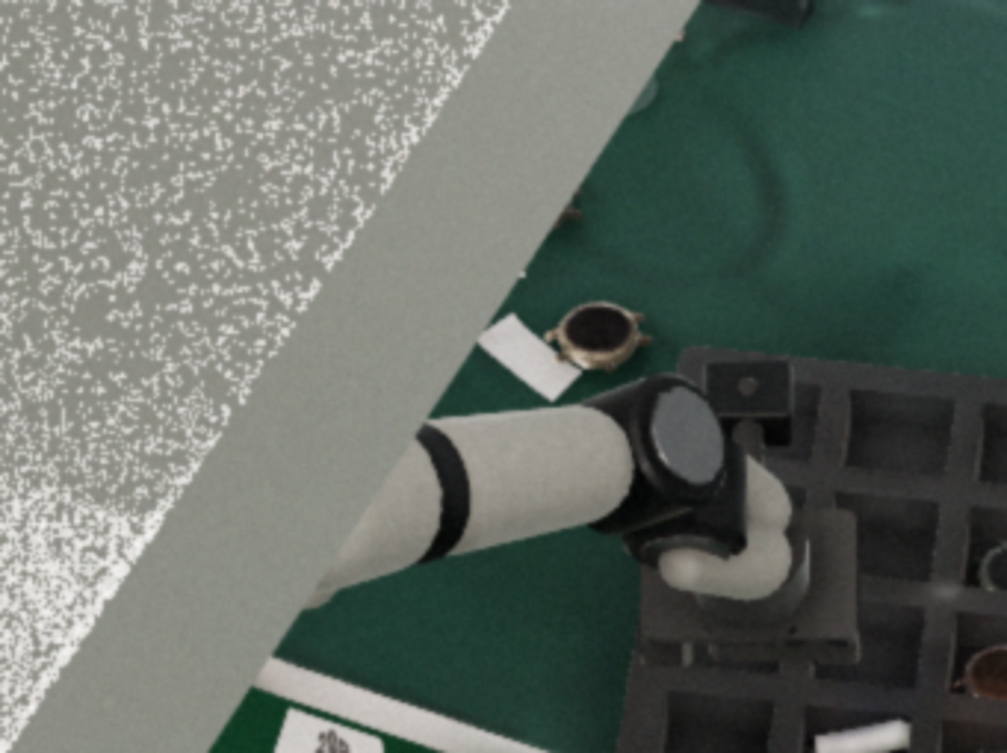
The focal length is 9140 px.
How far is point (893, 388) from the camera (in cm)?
459.8
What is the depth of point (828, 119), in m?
4.773
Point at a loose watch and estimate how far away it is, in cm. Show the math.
Location: (603, 323)
Opposite edges: (555, 329), (649, 342)
Size in pixels = √((649 − 555)² + (342 − 329)²) = 95 px
Actual size ≈ 4.9 cm
Distance = focal length × actual size ÷ size in pixels = 9140 × 4.9 ÷ 95 = 471.4 cm
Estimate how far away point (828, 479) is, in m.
4.559
